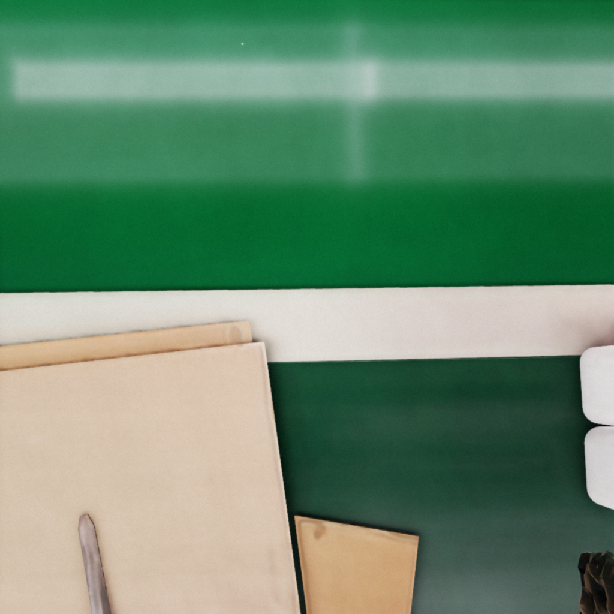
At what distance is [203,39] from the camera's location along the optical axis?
0.409 m

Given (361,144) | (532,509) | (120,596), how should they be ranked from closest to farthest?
(120,596)
(532,509)
(361,144)

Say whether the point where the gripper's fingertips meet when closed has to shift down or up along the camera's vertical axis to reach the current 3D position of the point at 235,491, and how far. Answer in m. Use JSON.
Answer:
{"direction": "down", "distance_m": 0.058}

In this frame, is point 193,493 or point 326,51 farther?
point 326,51

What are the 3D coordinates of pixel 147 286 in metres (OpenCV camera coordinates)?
(-0.094, -0.012, 0.388)

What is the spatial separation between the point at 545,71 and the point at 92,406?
0.343m

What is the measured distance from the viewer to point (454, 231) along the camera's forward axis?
40.0cm

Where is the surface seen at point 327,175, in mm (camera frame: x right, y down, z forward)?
(12, -80, 401)

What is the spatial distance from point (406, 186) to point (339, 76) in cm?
8.1

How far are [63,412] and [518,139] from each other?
1.040 ft

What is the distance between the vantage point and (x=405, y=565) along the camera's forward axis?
36.5 centimetres

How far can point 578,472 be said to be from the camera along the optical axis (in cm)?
38.0

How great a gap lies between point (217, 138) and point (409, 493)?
0.786 feet

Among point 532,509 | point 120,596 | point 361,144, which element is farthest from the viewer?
point 361,144

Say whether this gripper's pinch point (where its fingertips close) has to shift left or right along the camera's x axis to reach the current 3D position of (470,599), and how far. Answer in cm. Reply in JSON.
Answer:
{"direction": "right", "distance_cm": 9.8}

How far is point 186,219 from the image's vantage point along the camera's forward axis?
39.4 centimetres

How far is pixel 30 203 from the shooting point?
39.1cm

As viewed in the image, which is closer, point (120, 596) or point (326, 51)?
point (120, 596)

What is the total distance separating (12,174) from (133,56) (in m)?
0.103

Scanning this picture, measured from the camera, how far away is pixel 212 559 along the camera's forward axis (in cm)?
35.8

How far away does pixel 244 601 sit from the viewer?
1.168ft

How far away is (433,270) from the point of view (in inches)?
15.61

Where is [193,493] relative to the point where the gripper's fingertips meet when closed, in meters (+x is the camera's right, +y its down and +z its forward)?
(-0.057, 0.059, 0.270)

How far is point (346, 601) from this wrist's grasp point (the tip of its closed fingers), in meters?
0.295

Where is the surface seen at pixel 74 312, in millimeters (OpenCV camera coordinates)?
(-134, 3, 378)

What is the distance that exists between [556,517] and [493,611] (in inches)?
2.49

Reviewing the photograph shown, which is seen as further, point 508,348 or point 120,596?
point 508,348
